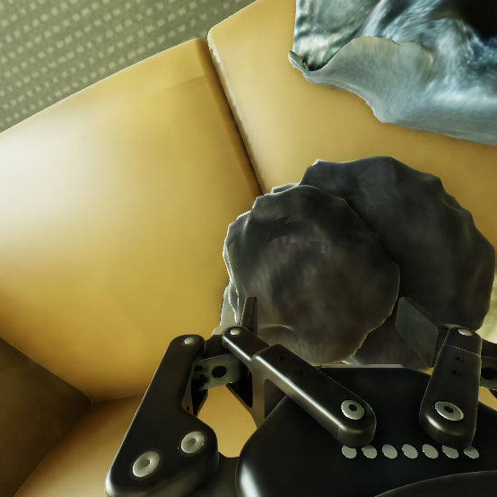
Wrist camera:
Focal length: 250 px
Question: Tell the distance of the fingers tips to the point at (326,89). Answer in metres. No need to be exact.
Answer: Approx. 0.25 metres

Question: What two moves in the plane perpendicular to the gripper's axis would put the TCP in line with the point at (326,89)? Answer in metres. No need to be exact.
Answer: Right: 0.03 metres and up: 0.18 metres

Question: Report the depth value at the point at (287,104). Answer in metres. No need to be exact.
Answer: Approx. 0.30 metres

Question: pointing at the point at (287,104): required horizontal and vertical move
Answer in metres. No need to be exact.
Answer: Left: 0.02 metres and up: 0.17 metres

